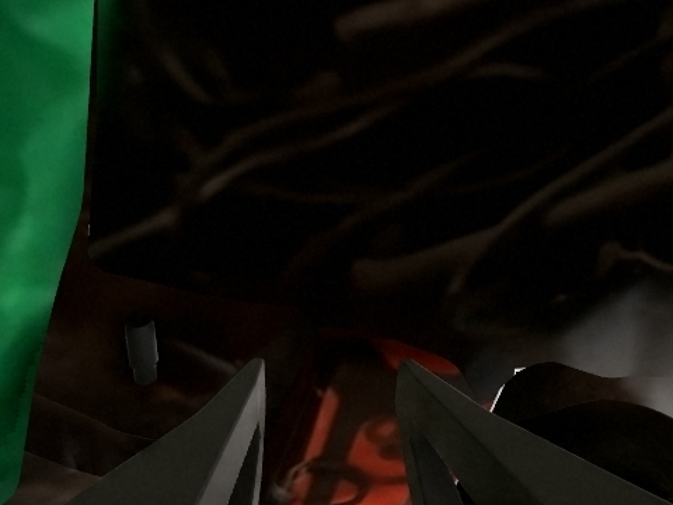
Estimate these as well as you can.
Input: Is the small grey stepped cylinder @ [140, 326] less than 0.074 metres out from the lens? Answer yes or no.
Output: No.
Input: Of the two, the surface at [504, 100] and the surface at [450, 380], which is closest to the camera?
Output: The surface at [504, 100].
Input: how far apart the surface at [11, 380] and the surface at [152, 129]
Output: About 0.077 metres.
